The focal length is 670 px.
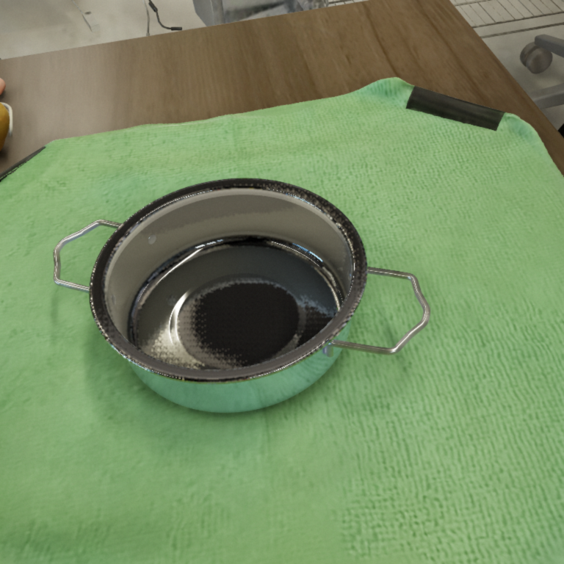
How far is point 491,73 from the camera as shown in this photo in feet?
1.234

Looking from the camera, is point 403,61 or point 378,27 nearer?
point 403,61

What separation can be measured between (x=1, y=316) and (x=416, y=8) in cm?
31.8

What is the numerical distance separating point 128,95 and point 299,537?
27.6 cm

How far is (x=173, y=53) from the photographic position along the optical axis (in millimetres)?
416

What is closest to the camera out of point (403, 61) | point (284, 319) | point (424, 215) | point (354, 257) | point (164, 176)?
point (354, 257)

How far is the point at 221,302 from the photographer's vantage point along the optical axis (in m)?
0.271

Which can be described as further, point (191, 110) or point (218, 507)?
point (191, 110)

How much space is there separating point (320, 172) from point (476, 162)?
7.4 centimetres

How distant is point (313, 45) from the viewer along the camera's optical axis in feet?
1.348

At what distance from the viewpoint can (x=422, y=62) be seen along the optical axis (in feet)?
1.278

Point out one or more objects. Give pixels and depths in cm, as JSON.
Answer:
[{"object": "silver pot", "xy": [231, 268], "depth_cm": 28.3}]

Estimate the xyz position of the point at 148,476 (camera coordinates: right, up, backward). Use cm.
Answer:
(-4.4, -6.4, -22.3)

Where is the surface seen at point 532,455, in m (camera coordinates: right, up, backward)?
(0.081, -0.056, -0.219)

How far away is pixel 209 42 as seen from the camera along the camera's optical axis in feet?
1.388

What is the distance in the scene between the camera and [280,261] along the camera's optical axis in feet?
0.932

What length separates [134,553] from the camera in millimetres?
207

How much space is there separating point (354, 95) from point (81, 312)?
0.618 ft
